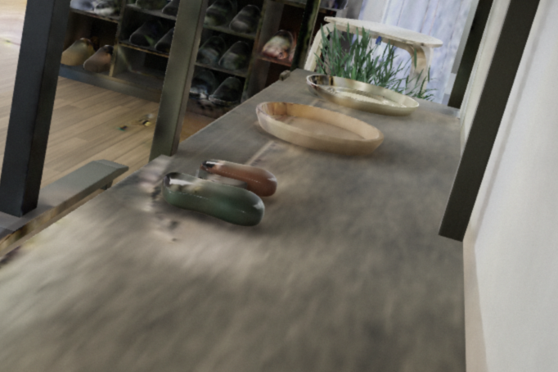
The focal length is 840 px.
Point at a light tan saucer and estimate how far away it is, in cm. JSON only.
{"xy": [339, 132], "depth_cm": 119.7}
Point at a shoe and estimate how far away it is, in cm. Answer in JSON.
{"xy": [241, 56], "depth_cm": 301.2}
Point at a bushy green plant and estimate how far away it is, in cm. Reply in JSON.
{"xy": [359, 78], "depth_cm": 200.8}
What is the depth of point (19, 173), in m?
1.58
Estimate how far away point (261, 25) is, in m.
2.88
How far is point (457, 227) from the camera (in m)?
0.86
